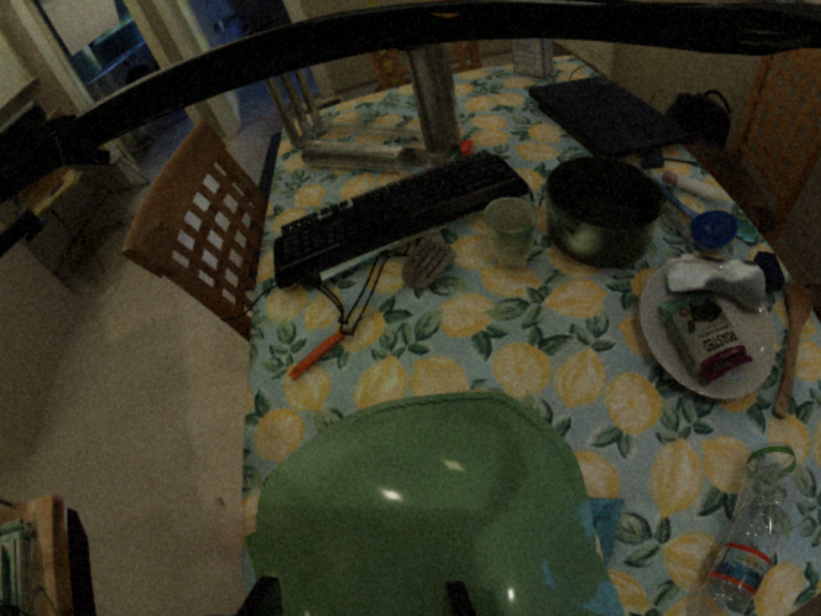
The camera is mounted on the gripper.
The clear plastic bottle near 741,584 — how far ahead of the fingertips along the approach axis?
11.8 centimeters.
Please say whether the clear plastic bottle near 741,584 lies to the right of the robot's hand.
Yep.
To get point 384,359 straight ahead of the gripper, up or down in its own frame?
Up.
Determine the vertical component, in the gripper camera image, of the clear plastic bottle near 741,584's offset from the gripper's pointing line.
Down 14.6 centimeters.
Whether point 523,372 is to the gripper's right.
Yep.
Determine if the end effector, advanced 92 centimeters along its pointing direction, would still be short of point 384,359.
Nope.
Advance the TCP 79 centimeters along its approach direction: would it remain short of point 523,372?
Nope.
